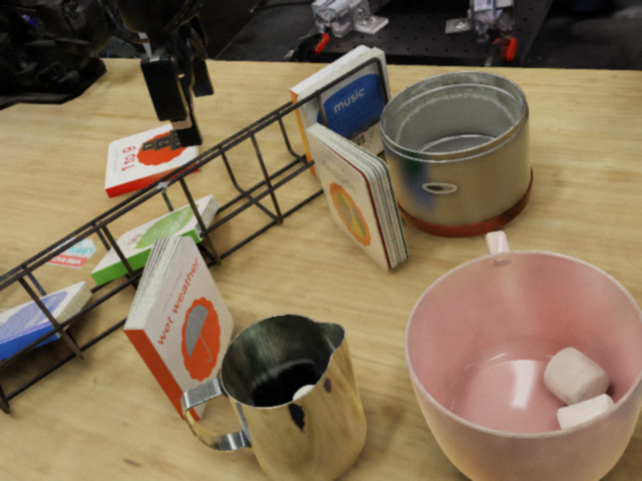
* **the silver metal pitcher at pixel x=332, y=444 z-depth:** 42.1 centimeters
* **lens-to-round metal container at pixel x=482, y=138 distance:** 61.3 centimeters
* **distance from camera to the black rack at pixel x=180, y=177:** 53.1 centimeters
